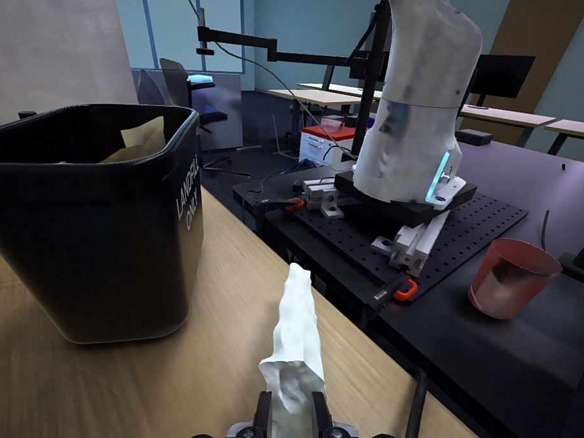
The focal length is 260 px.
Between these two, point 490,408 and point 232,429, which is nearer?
point 232,429

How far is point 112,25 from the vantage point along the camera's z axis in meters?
0.676

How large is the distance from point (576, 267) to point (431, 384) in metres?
0.837

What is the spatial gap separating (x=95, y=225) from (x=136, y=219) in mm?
22

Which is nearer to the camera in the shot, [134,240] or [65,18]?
[134,240]

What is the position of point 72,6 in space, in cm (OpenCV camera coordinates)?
(-51.2, -49.4, 62.1)

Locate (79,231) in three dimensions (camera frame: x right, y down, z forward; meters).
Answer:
(-0.127, 0.008, 0.155)

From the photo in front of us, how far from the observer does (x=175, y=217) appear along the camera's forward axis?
0.622ft

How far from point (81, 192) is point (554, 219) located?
818 millimetres

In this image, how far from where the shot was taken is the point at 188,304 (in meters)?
0.242

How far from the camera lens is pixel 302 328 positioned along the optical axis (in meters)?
0.179

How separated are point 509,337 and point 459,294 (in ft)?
0.232

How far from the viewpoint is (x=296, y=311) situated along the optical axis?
192mm

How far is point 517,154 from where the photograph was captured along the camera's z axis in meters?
1.020

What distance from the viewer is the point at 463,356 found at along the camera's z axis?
0.931 ft

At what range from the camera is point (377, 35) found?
681 mm

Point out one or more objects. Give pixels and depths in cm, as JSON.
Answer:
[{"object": "black power cord", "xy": [416, 404], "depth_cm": 17.8}, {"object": "red cup", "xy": [506, 285], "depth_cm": 30.3}, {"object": "black bin", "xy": [89, 272], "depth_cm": 17.2}, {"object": "white crumpled paper", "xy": [292, 415], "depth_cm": 15.3}]

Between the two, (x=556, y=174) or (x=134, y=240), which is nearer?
(x=134, y=240)
